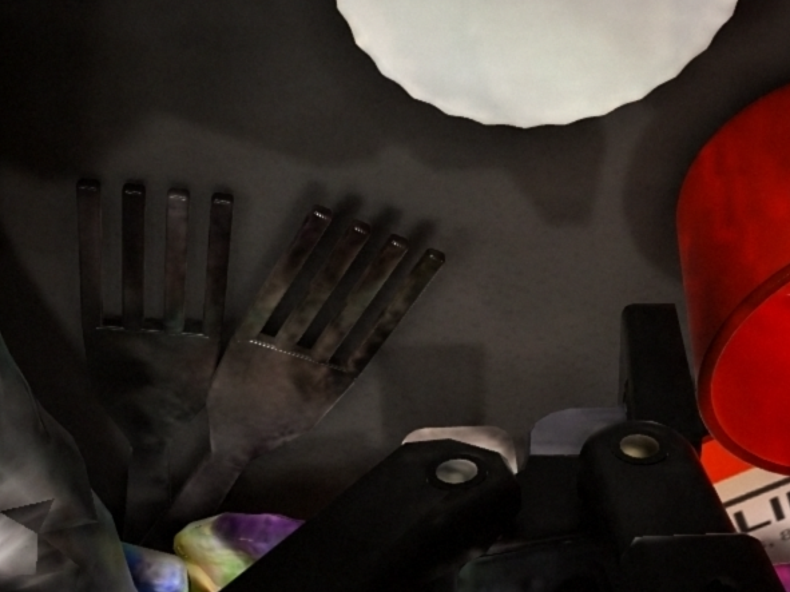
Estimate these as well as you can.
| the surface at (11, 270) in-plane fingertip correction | left: 0.114 metres and up: 0.003 metres |
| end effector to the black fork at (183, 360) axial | 0.032 metres |
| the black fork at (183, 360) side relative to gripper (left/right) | left |
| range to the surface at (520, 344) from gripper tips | 0.060 metres |
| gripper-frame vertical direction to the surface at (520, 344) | down |
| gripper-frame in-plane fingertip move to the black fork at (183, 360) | left: 0.091 metres and down: 0.016 metres |
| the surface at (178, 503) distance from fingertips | 0.119 metres |
